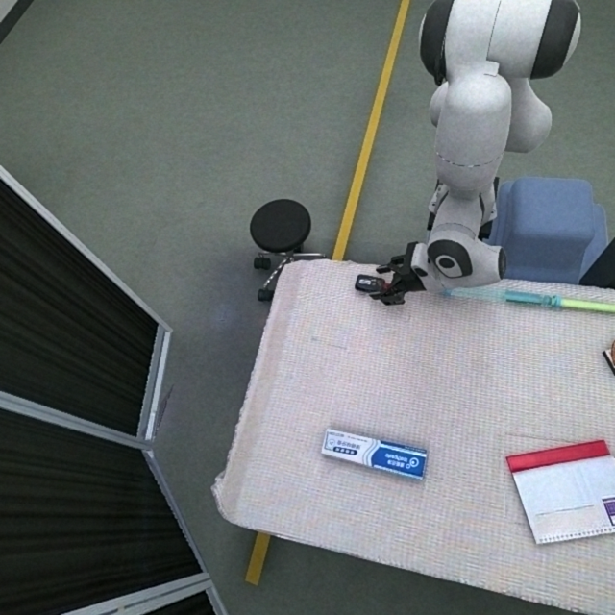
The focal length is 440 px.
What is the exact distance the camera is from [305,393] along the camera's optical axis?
1.102 m

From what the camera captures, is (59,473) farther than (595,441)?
Yes

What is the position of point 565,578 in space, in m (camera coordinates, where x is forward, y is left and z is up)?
(0.861, -0.507, -0.533)

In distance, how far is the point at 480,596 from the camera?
144.4 centimetres

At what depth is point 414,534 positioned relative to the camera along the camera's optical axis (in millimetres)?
932

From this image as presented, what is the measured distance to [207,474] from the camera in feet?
5.723

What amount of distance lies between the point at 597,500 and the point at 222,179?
2.179m

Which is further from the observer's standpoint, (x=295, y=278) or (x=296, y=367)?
(x=295, y=278)

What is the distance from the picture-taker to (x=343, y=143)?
2429 millimetres

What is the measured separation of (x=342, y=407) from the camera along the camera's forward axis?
1073 millimetres

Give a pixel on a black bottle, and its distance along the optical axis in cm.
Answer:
[374,285], 117.4 cm

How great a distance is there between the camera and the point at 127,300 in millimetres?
1706

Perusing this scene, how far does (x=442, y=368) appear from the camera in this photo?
1.080m

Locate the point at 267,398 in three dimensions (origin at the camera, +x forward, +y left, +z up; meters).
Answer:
(1.111, 0.101, -0.230)

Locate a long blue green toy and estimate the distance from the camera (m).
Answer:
(489,292), 1.115 m

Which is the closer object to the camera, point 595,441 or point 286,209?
point 595,441

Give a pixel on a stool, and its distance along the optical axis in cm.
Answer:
(281,231), 178.7 cm

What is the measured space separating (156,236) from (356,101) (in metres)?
1.392

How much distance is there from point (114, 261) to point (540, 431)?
207.8cm

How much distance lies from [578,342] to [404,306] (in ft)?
1.381
